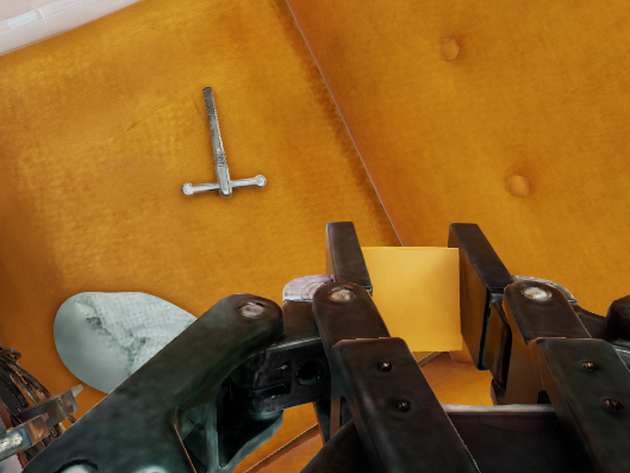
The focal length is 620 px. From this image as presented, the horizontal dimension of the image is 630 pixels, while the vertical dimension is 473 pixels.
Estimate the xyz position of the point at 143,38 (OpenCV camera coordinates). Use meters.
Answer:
(-0.233, -0.268, 0.810)

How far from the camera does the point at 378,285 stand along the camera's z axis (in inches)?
6.04

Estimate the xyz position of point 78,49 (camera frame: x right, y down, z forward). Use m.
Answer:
(-0.314, -0.248, 0.786)

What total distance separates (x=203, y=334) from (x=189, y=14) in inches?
31.76

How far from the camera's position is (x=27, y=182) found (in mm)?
758

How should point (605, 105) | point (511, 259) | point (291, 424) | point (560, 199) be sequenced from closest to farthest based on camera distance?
point (605, 105), point (560, 199), point (511, 259), point (291, 424)

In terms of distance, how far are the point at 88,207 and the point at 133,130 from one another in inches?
4.66

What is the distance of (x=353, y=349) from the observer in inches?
3.88

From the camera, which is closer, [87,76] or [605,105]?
[605,105]

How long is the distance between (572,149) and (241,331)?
1.968ft

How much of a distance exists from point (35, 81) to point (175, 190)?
22.9 cm

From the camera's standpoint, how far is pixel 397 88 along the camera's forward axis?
2.438 feet

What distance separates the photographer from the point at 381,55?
740mm

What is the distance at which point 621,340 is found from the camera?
4.81 inches

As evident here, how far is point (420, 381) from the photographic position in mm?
92

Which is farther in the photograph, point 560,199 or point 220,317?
point 560,199

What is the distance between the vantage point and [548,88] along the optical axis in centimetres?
63.0

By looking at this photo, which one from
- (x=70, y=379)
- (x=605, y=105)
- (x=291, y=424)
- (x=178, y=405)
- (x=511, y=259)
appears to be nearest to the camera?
(x=178, y=405)

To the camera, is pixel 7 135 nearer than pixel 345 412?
No

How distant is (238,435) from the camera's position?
0.12 m

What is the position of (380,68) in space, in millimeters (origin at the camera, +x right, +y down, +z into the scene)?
(79, -204, 749)

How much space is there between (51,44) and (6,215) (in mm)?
231

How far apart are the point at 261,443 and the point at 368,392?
0.132ft
